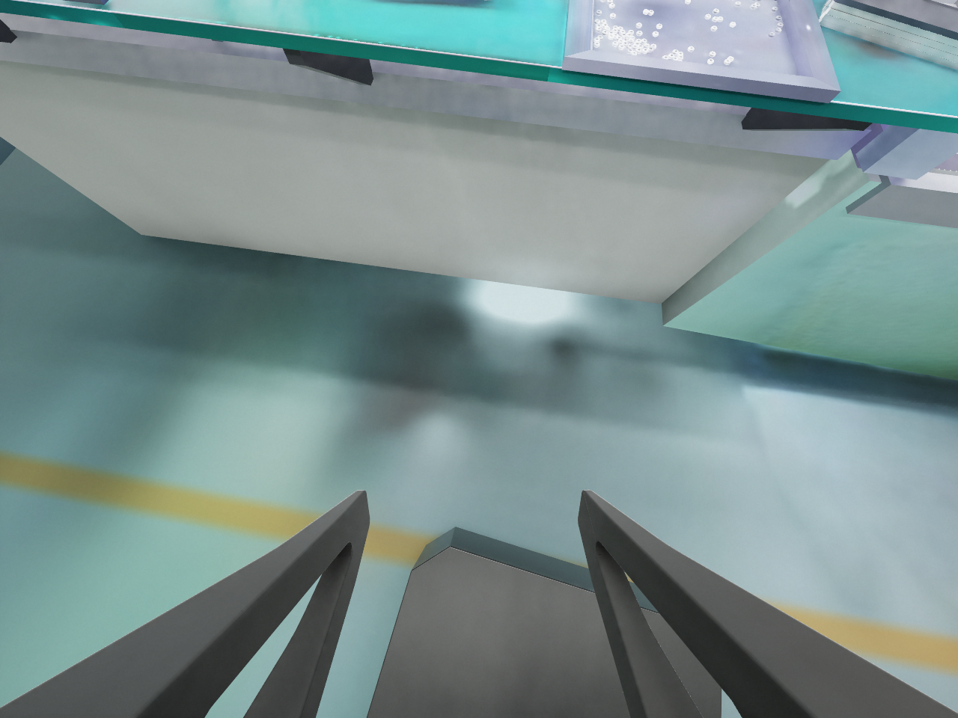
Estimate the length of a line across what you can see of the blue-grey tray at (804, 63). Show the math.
Actual size ~ 27.9 cm
Edges: (566, 20), (829, 52)
Apparent size = sqrt((829 - 566)**2 + (52 - 20)**2) = 265 px
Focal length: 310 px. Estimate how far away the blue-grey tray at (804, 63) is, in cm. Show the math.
Depth = focal length * actual size / apparent size = 310 * 27.9 / 265 = 32.6 cm
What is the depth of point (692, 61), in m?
0.330
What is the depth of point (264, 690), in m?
0.068
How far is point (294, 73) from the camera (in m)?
0.553
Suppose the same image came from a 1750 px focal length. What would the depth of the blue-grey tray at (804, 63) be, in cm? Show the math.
Depth = focal length * actual size / apparent size = 1750 * 27.9 / 265 = 184.2 cm
